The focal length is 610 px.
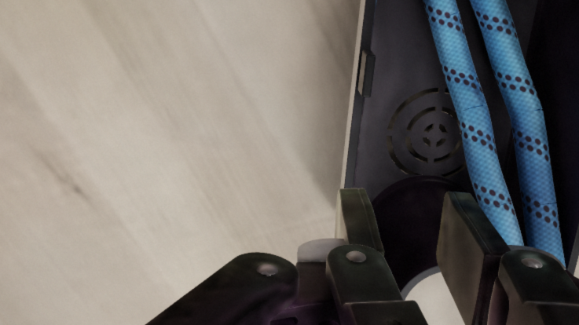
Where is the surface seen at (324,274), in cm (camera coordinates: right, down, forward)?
(0.7, 2.4, 13.2)

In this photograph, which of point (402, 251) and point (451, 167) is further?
point (451, 167)

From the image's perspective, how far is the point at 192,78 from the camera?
27.4 centimetres

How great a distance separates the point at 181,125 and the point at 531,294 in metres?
0.197

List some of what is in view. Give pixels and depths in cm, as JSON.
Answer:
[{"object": "blue rope", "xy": [532, 128], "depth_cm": 24.5}]

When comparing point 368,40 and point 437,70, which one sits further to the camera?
point 437,70

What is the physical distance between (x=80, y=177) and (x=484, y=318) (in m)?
0.209

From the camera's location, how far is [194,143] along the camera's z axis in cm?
28.5

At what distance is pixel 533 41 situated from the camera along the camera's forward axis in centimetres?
26.9

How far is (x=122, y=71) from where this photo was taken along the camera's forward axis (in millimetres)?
272

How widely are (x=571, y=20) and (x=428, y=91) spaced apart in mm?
65

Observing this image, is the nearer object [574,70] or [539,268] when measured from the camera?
[539,268]

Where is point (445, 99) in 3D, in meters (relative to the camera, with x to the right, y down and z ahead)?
(0.070, -0.029, 0.277)

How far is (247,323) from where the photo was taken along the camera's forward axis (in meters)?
0.107

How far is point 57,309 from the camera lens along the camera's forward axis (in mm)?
314

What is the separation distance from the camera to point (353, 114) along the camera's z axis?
221mm

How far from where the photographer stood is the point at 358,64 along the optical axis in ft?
0.705

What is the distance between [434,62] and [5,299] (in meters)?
0.241
